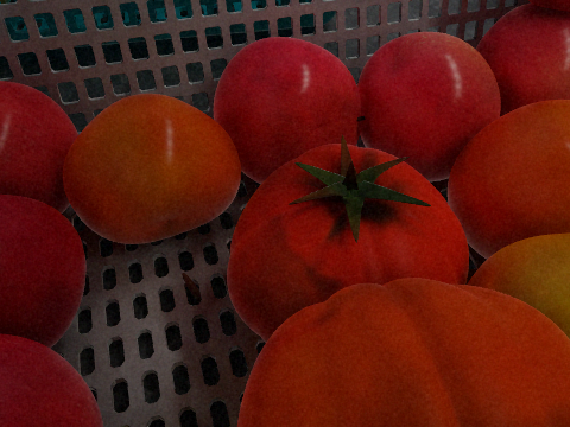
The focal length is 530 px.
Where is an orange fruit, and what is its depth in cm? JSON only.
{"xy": [195, 163], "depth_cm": 17.8}
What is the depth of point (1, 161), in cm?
16.9
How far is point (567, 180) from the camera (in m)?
0.161
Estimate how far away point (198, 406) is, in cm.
16.7
